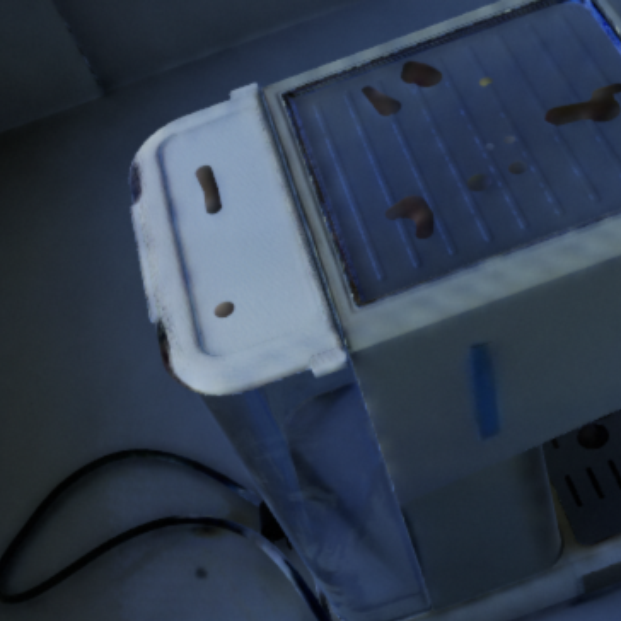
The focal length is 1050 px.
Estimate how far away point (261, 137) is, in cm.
49.9
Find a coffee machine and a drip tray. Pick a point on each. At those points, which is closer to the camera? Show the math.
Coffee machine: pixel (499, 284), depth ~ 41.6 cm
Drip tray: pixel (596, 528), depth ~ 61.8 cm
Comparison: 41.6 < 61.8
Closer: coffee machine
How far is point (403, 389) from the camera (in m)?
0.44
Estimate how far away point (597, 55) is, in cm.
48.5
